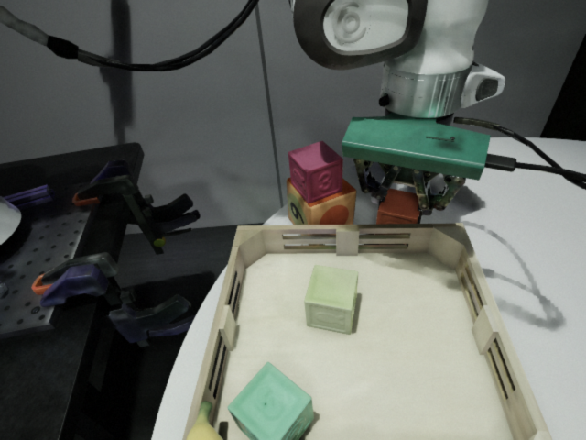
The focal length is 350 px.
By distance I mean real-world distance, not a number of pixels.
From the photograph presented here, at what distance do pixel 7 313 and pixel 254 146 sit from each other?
1.043 meters

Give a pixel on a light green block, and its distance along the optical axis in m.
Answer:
(339,288), 0.393 m

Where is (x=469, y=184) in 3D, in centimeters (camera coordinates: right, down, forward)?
(29.7, -5.9, 59.4)

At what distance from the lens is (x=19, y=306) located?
442mm

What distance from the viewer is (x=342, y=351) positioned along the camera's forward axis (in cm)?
39.4

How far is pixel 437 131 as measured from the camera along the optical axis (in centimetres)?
33.6

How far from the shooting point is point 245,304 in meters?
0.450

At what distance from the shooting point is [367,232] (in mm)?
468

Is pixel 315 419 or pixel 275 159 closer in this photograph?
pixel 315 419

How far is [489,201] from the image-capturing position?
0.561m

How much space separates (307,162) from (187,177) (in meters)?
1.123

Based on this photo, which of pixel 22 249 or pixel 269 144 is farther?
pixel 269 144

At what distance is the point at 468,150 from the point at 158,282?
135.9 centimetres

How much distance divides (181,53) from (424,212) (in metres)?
1.004

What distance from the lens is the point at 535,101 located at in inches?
50.88

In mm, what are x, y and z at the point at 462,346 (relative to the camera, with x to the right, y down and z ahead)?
(186, 139, 386)

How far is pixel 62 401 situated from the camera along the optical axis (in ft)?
1.191

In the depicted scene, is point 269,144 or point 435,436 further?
point 269,144

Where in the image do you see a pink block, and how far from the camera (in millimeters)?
[308, 162], 444 millimeters
